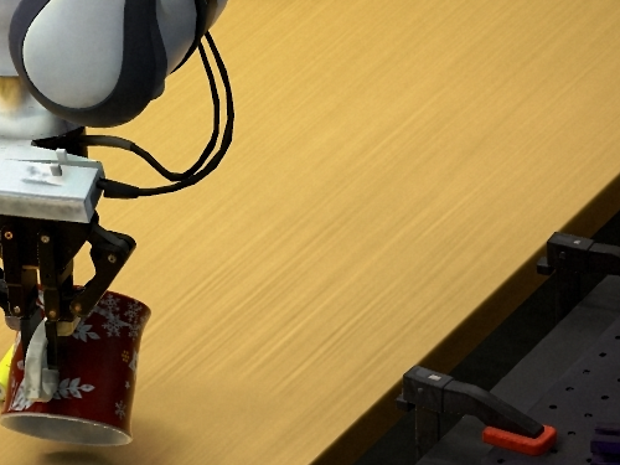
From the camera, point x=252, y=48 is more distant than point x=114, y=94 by 2.9 ft.
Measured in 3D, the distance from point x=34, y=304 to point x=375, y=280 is 1.2 ft.
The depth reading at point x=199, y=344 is 11.5 ft.
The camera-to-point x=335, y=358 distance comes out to 11.4 ft.
